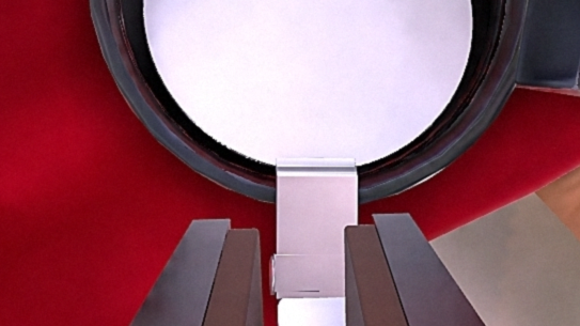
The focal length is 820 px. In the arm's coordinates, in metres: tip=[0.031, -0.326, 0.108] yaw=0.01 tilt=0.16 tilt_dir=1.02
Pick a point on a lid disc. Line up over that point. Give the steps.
Lid disc: at (241, 0)
Spot straight below the gripper: (268, 206)
Gap right in the image ~ -0.004 m
Gap up in the image ~ 0.037 m
Image right, in the arm's axes = (cos(yaw), sin(yaw)) = (cos(0.01), sin(0.01)) = (1.000, 0.010)
Image up, in the arm's axes = (-sin(yaw), cos(yaw)) = (-0.010, 1.000)
Move = gap right * image right + gap up * image up = -0.004 * (1.000, 0.010) + 0.037 * (-0.010, 1.000) = (-0.004, 0.037) m
Goal = tip + move = (0.031, -0.326) + (-0.004, 0.037) = (0.027, -0.289) m
Length of the move = sqrt((-0.004)**2 + 0.037**2) = 0.037 m
Lined up already (within 0.02 m)? 0.037 >= 0.02, so no
